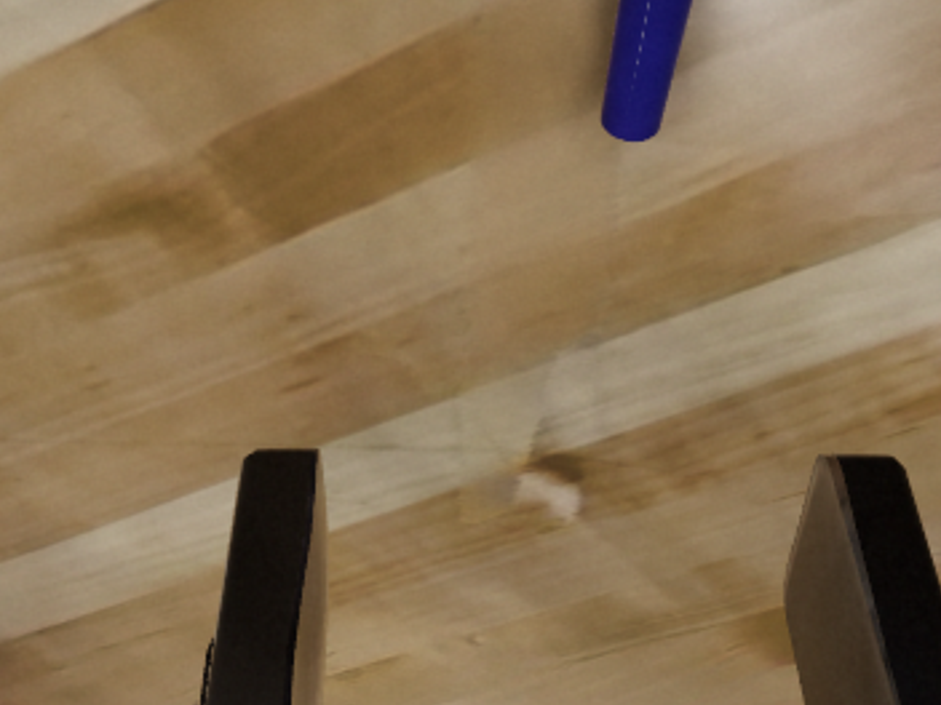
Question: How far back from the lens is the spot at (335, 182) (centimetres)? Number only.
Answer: 25.0

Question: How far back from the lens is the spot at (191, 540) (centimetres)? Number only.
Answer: 32.4

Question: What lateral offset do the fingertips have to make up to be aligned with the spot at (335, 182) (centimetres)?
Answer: 3.0 to the left

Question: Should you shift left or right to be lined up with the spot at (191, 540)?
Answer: left

